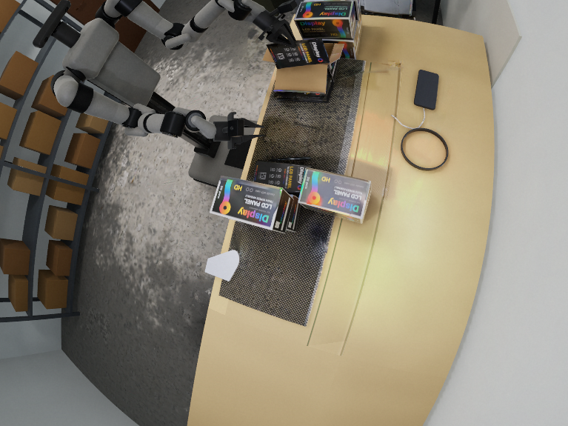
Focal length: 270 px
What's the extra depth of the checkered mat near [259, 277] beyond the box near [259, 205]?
18.6 centimetres

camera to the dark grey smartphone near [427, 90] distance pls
72.8 centimetres

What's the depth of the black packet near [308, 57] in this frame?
70.0 centimetres

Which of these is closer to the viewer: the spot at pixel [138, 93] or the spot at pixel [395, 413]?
The spot at pixel [395, 413]

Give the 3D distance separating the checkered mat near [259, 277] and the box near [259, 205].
28.9 centimetres

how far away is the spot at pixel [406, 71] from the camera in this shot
76.9 centimetres

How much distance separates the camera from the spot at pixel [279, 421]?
71.6 centimetres

